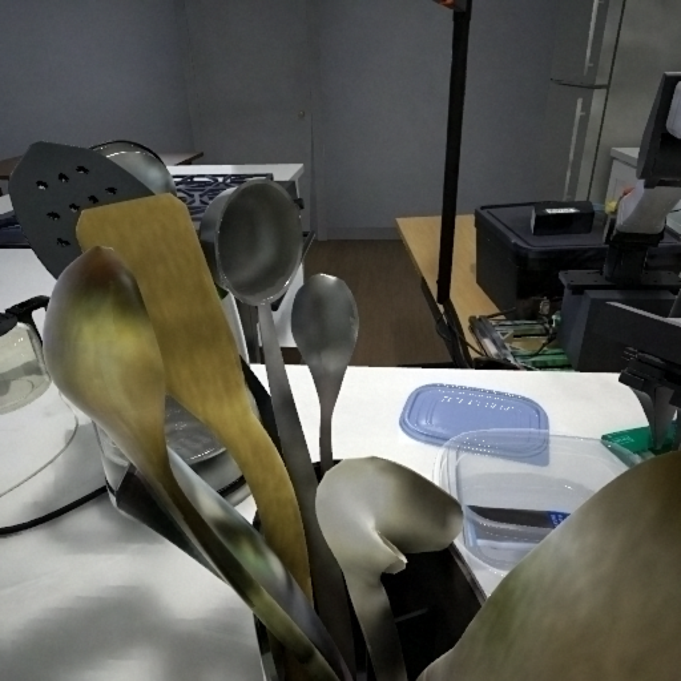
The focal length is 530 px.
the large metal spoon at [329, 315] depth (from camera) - 337 millimeters
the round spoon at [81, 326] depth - 169 millimeters
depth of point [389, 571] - 261 millimeters
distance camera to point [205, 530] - 211 millimeters
